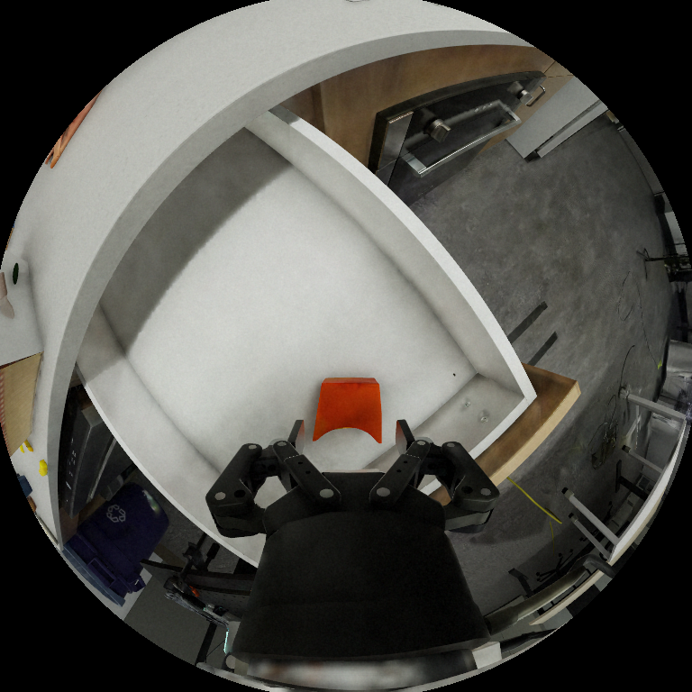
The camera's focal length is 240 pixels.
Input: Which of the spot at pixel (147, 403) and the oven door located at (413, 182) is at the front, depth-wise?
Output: When the spot at pixel (147, 403) and the oven door located at (413, 182) are compared by distance to the camera, the closer is the spot at pixel (147, 403).
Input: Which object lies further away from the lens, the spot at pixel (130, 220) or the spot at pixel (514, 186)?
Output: Of the spot at pixel (130, 220) and the spot at pixel (514, 186), the more distant from the viewpoint is the spot at pixel (514, 186).
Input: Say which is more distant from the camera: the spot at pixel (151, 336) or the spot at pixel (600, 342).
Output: Between the spot at pixel (151, 336) and the spot at pixel (600, 342), the more distant from the lens is the spot at pixel (600, 342).
